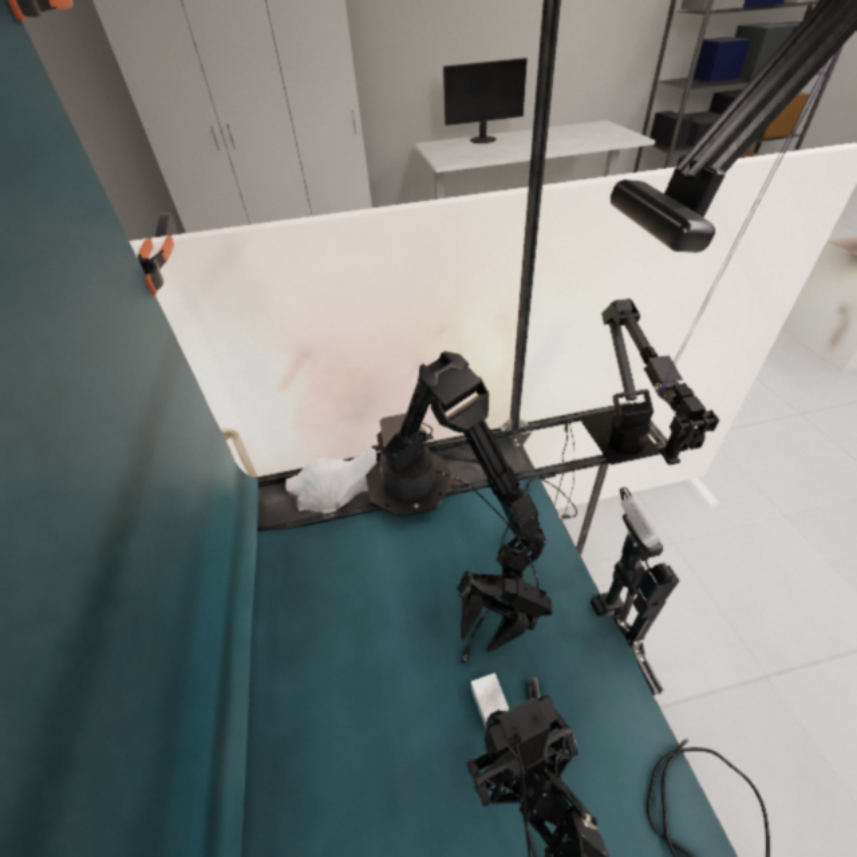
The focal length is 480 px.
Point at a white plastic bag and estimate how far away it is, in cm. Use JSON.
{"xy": [346, 482], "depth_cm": 118.4}
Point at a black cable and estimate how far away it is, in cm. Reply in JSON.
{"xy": [648, 810], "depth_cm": 71.4}
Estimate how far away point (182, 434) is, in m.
0.868
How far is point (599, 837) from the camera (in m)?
0.526
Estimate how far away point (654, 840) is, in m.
0.695
